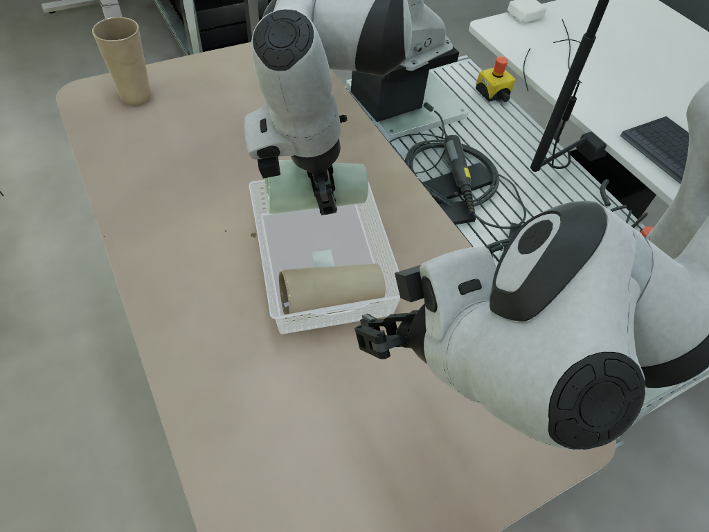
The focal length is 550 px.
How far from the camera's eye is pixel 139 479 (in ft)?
5.29

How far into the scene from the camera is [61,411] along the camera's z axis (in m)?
1.72

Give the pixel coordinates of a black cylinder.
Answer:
[458, 172]

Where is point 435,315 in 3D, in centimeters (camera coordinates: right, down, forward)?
(7.0, 4.3, 47.7)

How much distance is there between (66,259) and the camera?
6.773 ft

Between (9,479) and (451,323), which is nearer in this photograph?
(451,323)

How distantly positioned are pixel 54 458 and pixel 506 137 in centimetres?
159.5

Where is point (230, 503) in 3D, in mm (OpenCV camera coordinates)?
(-163, 315, 724)

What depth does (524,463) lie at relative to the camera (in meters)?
0.78

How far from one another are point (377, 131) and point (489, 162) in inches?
12.86

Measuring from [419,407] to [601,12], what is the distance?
75.0 cm

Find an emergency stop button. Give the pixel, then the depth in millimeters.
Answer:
[495,82], 1493 millimeters

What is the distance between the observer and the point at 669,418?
182.8cm

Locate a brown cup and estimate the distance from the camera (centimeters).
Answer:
(126, 35), 114.0 centimeters

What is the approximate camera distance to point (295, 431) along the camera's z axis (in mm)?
787

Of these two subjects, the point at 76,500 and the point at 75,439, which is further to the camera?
the point at 75,439

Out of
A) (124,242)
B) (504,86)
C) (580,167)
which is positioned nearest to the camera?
(124,242)

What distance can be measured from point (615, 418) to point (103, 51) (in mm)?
1123

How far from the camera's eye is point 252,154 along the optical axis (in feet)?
2.42

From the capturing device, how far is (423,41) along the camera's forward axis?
1301 millimetres
